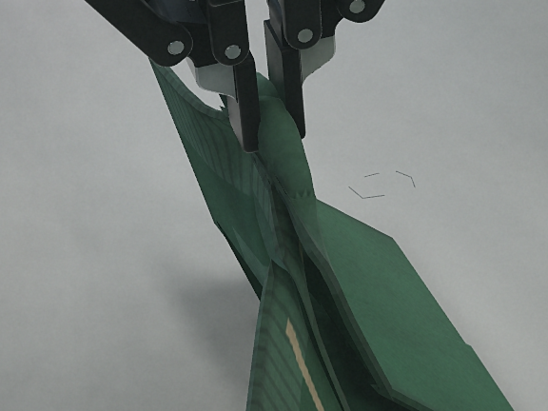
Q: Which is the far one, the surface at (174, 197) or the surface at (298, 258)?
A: The surface at (174, 197) is farther.
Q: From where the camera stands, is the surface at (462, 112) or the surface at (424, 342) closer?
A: the surface at (424, 342)
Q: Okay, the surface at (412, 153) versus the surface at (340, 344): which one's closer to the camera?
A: The surface at (340, 344) sits closer.
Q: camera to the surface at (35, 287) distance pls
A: Maybe 89 cm.
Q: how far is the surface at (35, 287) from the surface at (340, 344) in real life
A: Approximately 14 cm.
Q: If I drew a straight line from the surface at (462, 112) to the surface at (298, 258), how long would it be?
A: Close to 31 cm.
